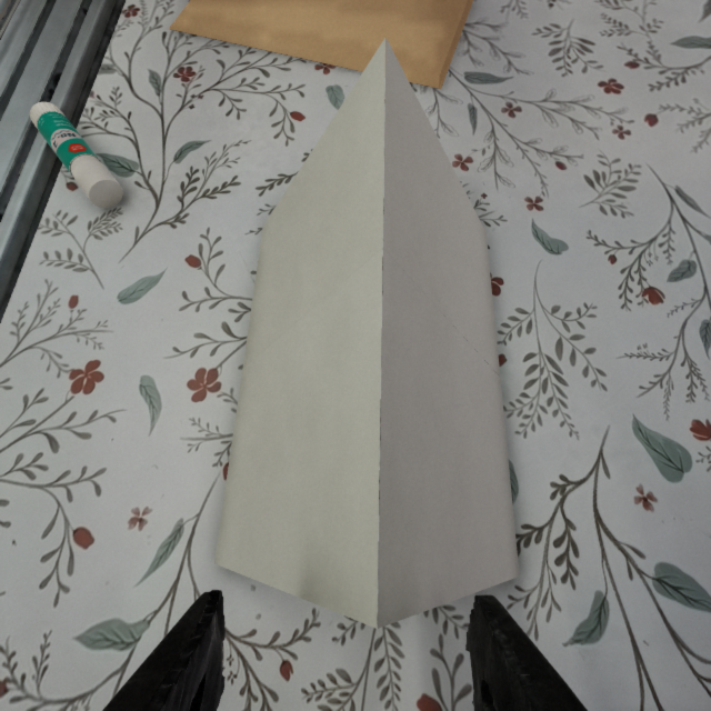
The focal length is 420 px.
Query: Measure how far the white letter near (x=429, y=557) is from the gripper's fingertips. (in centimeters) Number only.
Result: 3.1
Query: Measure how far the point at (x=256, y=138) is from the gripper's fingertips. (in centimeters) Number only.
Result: 29.2
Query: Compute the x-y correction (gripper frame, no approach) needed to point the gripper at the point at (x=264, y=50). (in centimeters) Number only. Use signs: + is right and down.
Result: (-6.7, -18.0)
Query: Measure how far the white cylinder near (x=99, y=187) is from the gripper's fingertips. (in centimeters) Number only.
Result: 27.0
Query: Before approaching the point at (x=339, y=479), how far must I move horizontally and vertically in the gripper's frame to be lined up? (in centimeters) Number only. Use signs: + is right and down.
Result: (-0.3, -1.3)
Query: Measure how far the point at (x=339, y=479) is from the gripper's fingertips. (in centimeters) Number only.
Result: 3.2
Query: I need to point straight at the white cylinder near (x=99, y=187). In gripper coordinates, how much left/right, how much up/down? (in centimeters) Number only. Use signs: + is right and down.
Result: (-15.1, -8.4)
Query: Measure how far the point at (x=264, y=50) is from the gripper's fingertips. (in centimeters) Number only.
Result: 37.6
